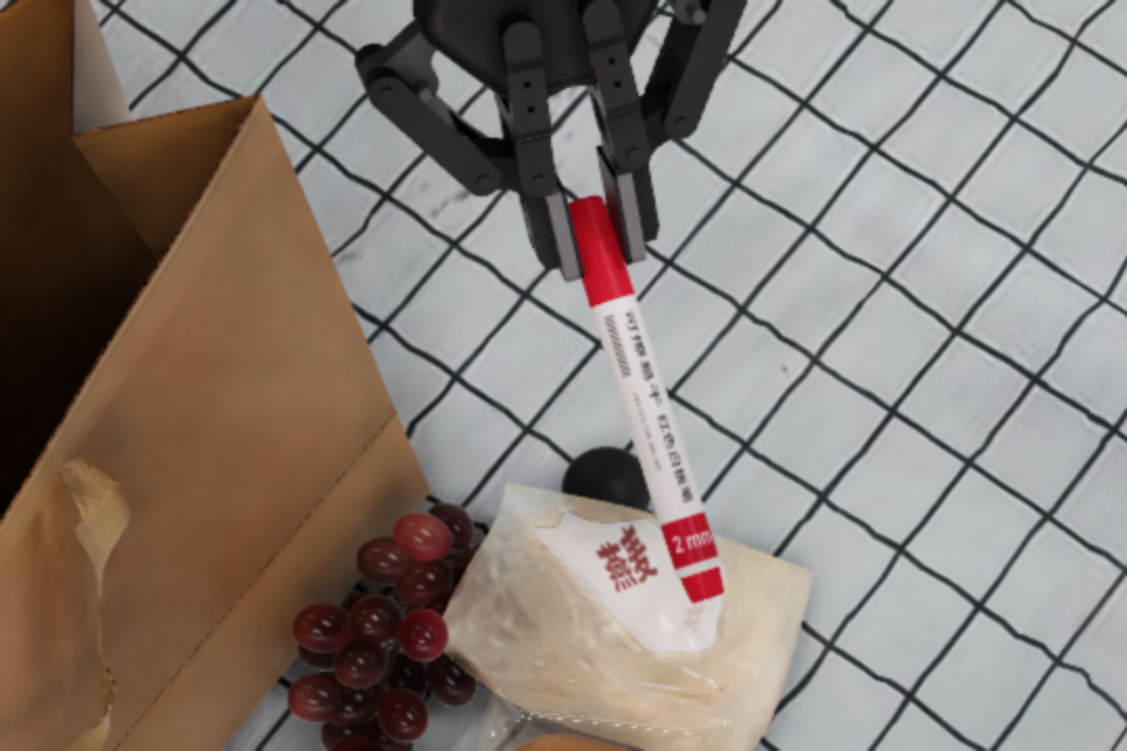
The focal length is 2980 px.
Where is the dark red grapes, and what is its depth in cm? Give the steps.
Position in the image: (382, 718)
Endpoints: (294, 622), (448, 629)
Apparent size = √((448 - 294)² + (629 - 622)²) = 154 px
Actual size ≈ 6.0 cm
Distance = focal length × actual size / apparent size = 2980 × 6.0 / 154 = 116.1 cm
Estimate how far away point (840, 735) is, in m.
1.16
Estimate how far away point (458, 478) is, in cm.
120.6
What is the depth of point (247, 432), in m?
1.06
